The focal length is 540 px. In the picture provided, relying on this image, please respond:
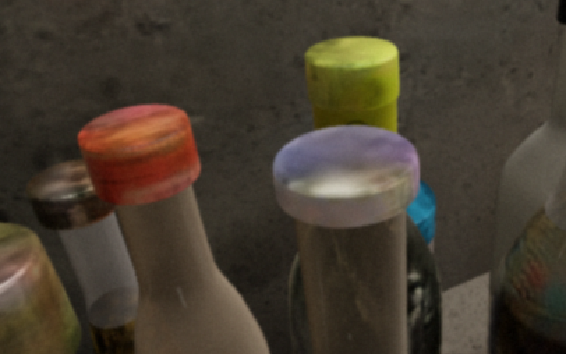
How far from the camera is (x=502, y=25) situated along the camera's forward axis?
1.082 ft

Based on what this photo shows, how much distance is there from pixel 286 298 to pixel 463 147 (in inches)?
6.32

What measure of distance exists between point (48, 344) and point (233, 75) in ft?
0.61

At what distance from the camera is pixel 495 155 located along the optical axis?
0.38 meters

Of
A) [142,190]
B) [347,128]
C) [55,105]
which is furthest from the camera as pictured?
[55,105]

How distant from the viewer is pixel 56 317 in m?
0.12

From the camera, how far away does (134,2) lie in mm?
250

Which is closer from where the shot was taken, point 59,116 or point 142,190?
point 142,190

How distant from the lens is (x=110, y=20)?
250 millimetres

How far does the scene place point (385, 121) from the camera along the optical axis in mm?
170

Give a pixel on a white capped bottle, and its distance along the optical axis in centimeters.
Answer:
[368, 191], 9.5 centimeters

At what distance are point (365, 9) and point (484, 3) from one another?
83 mm

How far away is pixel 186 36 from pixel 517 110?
0.781 ft

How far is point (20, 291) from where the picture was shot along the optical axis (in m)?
0.11

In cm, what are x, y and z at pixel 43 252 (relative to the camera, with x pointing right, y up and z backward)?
(-4.9, -1.6, -12.1)

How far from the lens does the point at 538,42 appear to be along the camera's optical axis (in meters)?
0.35

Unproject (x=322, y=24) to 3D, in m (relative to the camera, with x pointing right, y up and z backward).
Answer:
(0.022, 0.081, -0.286)

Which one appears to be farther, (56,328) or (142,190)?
(142,190)
